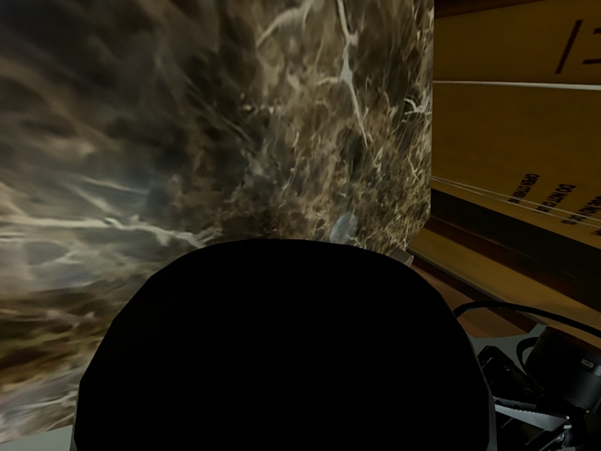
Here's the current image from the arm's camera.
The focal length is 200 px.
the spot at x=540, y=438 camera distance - 171 mm
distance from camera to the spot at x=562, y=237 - 937 mm
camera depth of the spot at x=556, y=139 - 453 mm
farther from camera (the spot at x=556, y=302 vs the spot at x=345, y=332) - the spot at x=556, y=302
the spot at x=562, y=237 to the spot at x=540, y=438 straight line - 1350 mm
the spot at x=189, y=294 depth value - 29 mm
